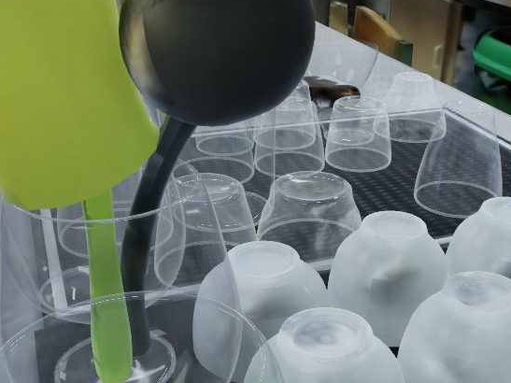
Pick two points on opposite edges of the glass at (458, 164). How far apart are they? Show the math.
True size ~ 9.3 cm
Edge pixels: (458, 100), (458, 217)
Apparent size = 217 - 100 = 117 px
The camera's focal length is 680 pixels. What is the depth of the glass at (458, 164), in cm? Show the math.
Distance = focal length * true size / apparent size = 680 * 9.3 / 117 = 54.1 cm
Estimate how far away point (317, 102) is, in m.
0.784
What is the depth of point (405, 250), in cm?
37.3
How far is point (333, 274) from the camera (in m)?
0.392
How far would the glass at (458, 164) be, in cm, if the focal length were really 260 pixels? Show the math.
Distance = focal length * true size / apparent size = 260 * 9.3 / 117 = 20.7 cm
